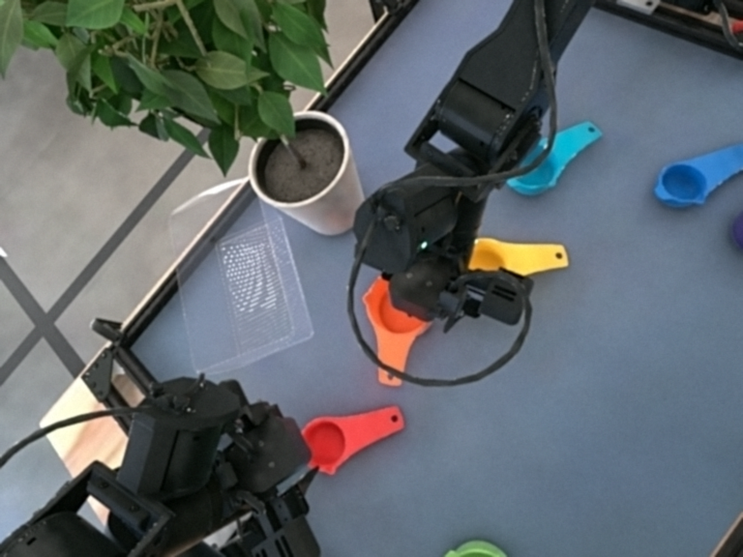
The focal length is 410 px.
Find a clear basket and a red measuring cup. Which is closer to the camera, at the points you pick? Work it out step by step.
Clear basket: pixel (217, 246), depth: about 65.9 cm
Red measuring cup: pixel (370, 428), depth: about 51.1 cm
Depths: 51.1 < 65.9
Closer to the camera: red measuring cup
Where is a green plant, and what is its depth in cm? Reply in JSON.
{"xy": [313, 193], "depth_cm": 50.9}
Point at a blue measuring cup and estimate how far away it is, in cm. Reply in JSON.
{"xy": [686, 188], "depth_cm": 51.3}
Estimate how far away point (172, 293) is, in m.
0.655
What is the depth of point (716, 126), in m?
0.526
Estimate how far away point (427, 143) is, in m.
0.326
